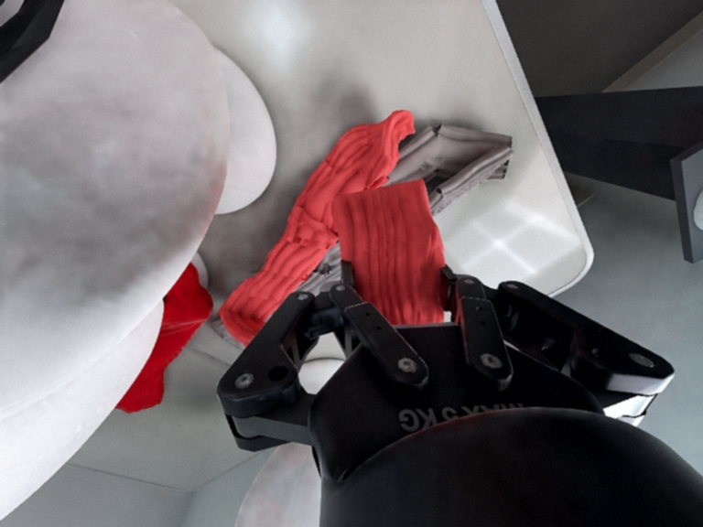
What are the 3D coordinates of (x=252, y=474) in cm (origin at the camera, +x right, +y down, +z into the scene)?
(-40.1, 85.1, 98.2)

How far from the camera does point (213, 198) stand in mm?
142

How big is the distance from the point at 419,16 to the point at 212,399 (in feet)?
2.231

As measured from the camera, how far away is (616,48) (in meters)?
0.801

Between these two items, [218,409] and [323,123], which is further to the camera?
[218,409]

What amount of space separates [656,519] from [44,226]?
0.131m

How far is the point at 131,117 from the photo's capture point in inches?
3.33

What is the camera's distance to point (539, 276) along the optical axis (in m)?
0.378

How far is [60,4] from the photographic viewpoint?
2.33 inches

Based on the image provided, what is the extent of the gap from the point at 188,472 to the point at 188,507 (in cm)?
84.2

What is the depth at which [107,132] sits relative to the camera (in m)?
0.078

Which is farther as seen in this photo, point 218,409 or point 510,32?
point 510,32

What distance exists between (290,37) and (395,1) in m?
0.096

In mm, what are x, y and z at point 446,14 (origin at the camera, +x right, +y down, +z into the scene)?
(84, -221, 216)

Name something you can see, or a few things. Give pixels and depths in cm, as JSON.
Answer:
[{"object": "coral pink scarf", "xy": [391, 229], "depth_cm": 15.2}]

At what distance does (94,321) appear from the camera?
9.2 centimetres

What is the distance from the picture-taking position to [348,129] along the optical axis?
0.852 ft

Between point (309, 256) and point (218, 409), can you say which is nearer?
point (309, 256)
